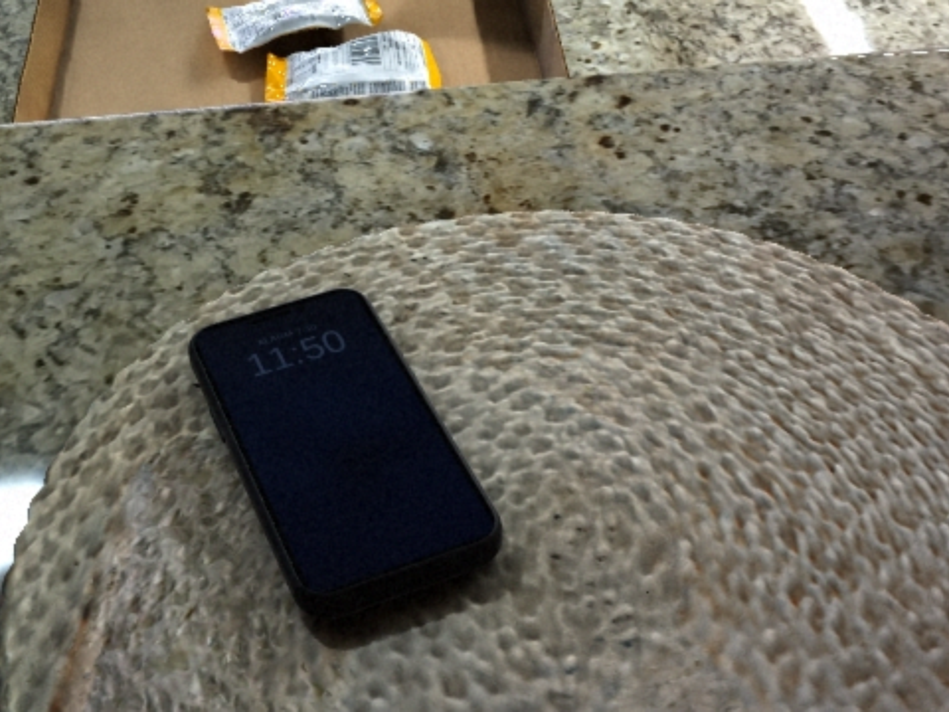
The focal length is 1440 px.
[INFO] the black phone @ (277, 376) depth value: 53 cm.
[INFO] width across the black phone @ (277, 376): 7 cm.
